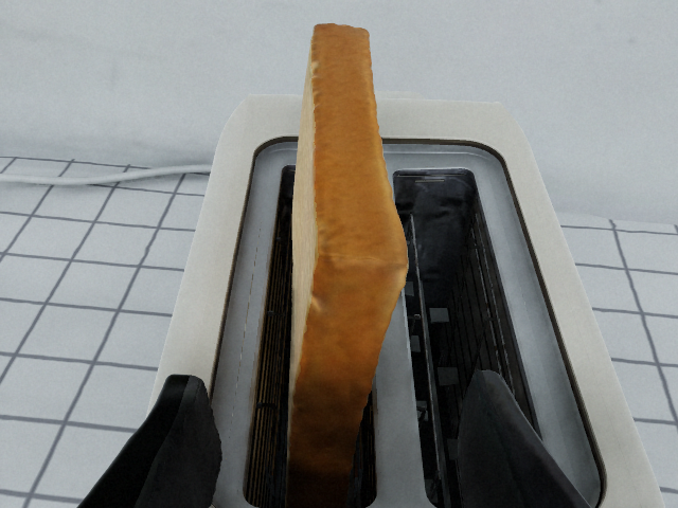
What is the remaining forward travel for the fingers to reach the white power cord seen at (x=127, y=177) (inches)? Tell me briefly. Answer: 13.1 inches from the fingertips.
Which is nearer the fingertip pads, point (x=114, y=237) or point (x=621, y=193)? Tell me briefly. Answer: That's point (x=114, y=237).
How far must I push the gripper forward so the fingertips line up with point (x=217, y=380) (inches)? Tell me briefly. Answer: Close to 1.2 inches.
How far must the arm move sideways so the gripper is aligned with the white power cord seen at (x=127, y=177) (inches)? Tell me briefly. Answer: 6.4 inches left, approximately.
